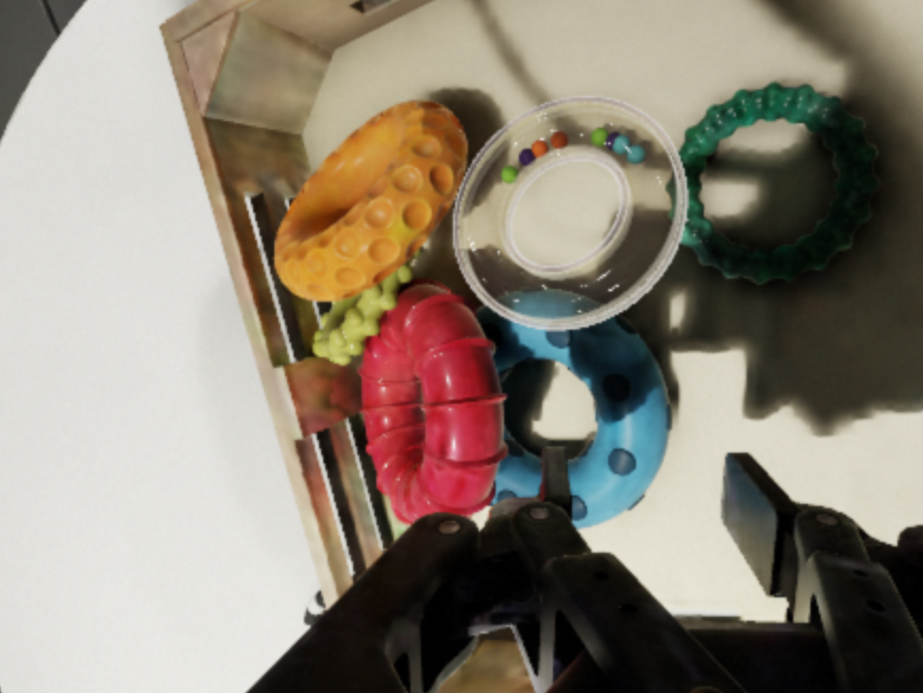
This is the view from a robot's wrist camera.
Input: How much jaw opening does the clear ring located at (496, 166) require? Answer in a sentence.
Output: For the clear ring located at (496, 166), the width is 81 millimeters.
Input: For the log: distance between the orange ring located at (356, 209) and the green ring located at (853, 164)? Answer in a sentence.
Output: A straight line from the orange ring located at (356, 209) to the green ring located at (853, 164) would be 157 millimeters long.
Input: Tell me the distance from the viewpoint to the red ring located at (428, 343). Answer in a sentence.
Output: Seen from the camera, the red ring located at (428, 343) lies at a depth of 186 millimeters.
